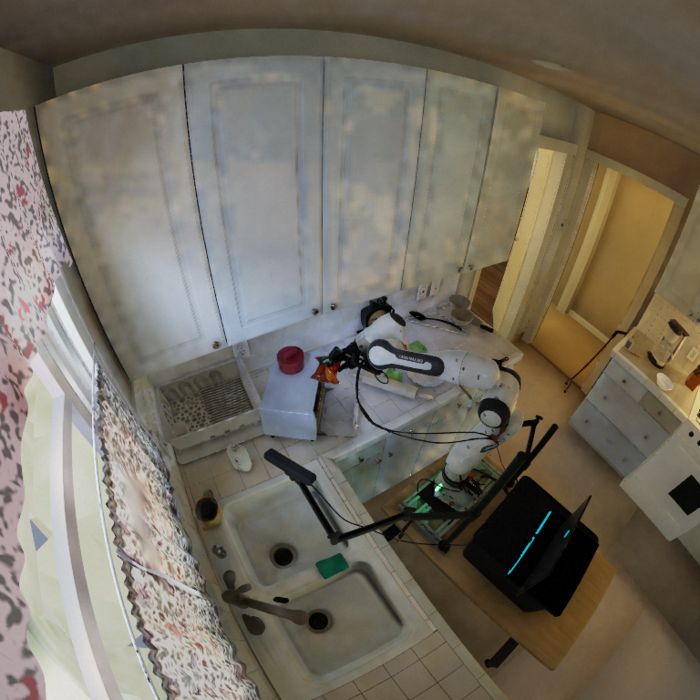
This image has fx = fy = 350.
closer to camera: the cabinet door @ (375, 186) or the white dish rack @ (181, 442)?
=> Going with the cabinet door.
closer to camera: the red bag @ (324, 374) or the surface at (217, 504)?
=> Going with the surface at (217, 504).
closer to camera: the surface at (266, 341) or the surface at (557, 603)?
=> Going with the surface at (557, 603).
